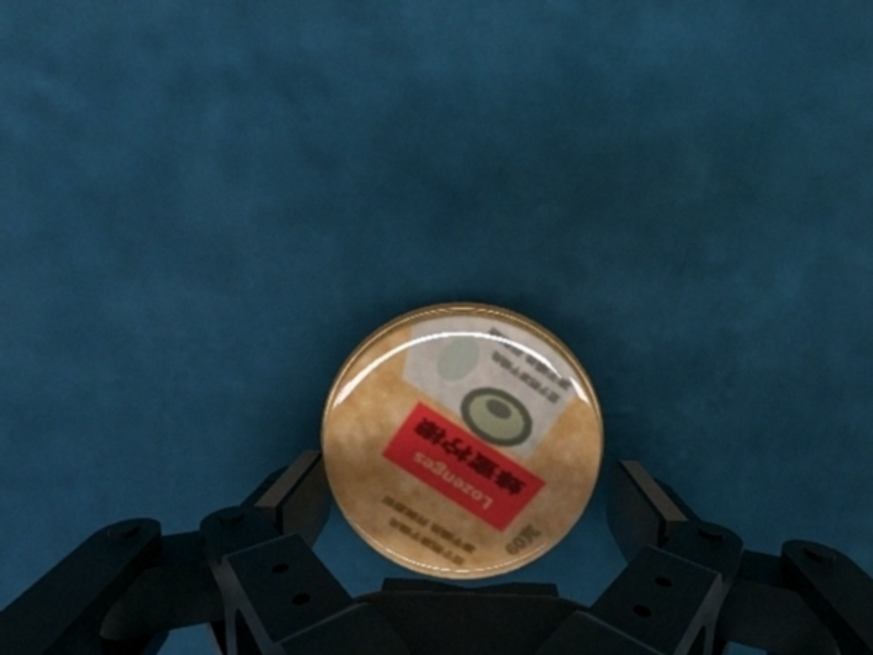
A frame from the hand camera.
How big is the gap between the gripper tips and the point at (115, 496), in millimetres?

120

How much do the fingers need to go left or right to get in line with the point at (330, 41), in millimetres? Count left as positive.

+40

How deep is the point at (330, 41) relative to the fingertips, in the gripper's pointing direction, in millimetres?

6

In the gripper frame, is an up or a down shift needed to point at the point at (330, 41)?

up

